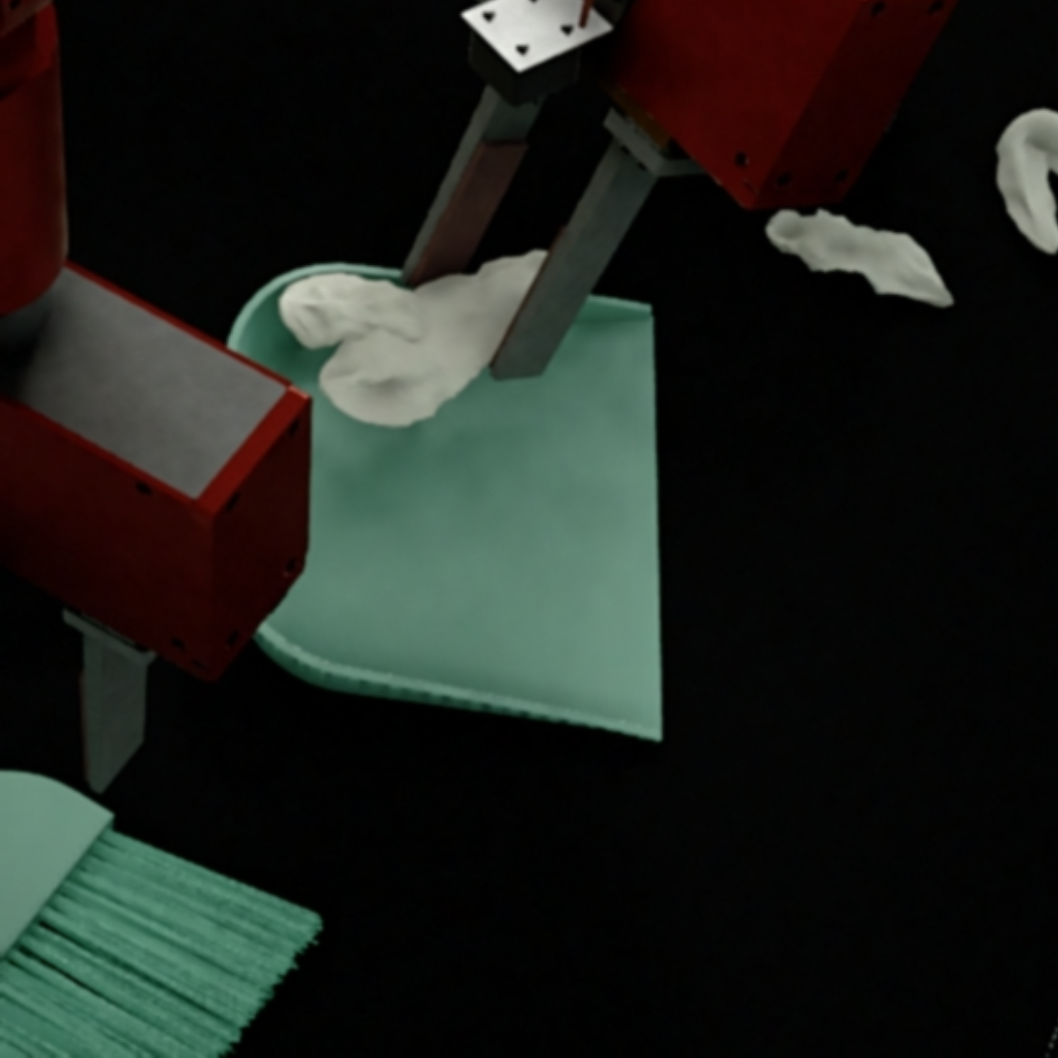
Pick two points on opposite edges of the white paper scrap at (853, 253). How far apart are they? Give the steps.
True span ~ 5.8 cm
Edge pixels: (765, 227), (939, 278)
Apparent span = sqrt((939 - 765)**2 + (278 - 227)**2) = 181 px
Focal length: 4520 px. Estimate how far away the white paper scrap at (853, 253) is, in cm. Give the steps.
Depth = focal length * true span / apparent span = 4520 * 5.8 / 181 = 144.8 cm
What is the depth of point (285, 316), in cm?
136.1
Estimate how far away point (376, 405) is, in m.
1.34
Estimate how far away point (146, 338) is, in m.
1.07
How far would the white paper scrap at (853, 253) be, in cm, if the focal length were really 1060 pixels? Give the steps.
Depth = focal length * true span / apparent span = 1060 * 5.8 / 181 = 34.0 cm
